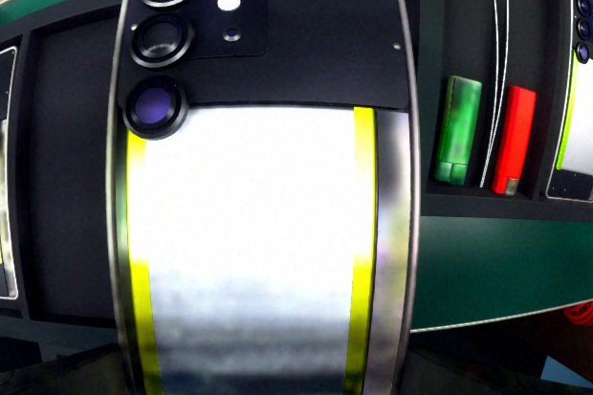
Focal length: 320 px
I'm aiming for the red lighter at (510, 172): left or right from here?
right

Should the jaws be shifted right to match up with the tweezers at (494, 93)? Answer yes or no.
Yes.

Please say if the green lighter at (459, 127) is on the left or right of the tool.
right

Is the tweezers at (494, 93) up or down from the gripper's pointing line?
up

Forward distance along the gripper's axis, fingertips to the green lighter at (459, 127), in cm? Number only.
8.1

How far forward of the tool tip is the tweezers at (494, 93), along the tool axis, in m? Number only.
0.073

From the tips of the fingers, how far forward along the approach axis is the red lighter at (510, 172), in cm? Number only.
9.0

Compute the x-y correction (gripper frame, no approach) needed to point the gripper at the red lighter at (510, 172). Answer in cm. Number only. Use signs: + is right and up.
15.9, 6.8

